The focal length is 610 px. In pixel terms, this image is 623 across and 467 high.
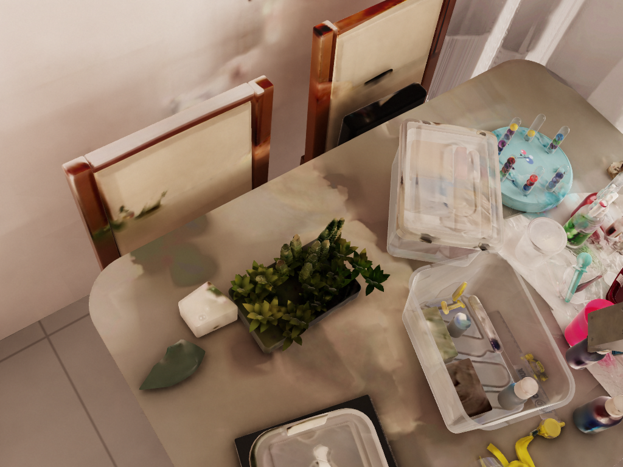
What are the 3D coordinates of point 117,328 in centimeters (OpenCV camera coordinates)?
(-29.9, 14.7, 94.2)

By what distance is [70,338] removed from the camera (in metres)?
1.692

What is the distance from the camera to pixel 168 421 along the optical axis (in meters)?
0.883

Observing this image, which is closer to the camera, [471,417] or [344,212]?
[471,417]

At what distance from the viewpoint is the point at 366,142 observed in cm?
117.3

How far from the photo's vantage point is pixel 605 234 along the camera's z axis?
1.128 metres

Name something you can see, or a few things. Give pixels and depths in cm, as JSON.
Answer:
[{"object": "green plant", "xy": [279, 292], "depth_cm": 95.5}, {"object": "clear tube", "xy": [561, 169], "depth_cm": 108.0}, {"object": "multicoloured bottle", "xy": [595, 420], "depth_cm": 89.7}]

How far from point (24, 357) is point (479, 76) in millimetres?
1361

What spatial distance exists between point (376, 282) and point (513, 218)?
1.131 feet

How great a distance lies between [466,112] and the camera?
1.239 m

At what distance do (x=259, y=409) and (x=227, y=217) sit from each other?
334 millimetres

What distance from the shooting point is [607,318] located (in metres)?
0.733

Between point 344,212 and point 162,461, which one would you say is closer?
point 344,212

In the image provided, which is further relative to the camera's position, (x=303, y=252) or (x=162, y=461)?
(x=162, y=461)

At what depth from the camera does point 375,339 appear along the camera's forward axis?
3.214 ft

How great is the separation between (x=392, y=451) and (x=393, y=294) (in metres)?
0.253

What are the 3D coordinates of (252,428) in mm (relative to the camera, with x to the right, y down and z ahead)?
(-86, 284, 891)

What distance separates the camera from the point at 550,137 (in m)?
1.231
